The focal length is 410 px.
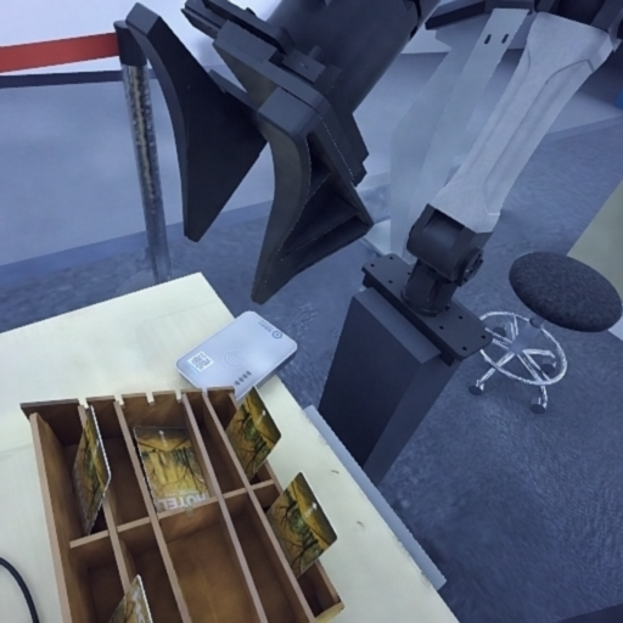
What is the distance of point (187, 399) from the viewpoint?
36.3 cm

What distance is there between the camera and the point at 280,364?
488 millimetres

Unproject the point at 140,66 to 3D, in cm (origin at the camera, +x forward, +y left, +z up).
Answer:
(95.0, 39.2, 56.2)

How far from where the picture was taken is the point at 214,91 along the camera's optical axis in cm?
21.4

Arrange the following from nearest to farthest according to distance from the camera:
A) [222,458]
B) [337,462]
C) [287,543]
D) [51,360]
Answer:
[287,543] < [222,458] < [337,462] < [51,360]

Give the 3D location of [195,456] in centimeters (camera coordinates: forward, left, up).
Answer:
(37.8, 10.6, -13.3)

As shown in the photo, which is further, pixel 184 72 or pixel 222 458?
pixel 222 458

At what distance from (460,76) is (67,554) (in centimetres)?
160.4

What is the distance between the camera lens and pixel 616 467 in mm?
1332

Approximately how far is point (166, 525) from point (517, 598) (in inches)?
43.94

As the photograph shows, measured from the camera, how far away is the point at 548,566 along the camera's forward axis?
109.3 centimetres

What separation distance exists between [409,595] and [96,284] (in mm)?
1531

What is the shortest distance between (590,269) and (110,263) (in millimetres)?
1717

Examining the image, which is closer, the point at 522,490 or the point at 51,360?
the point at 51,360

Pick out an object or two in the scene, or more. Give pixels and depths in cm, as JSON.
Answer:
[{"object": "card", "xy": [89, 494], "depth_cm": 28.1}]

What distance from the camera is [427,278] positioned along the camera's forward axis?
52.6 cm

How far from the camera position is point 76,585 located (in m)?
0.24

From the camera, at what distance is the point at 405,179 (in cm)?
170.9
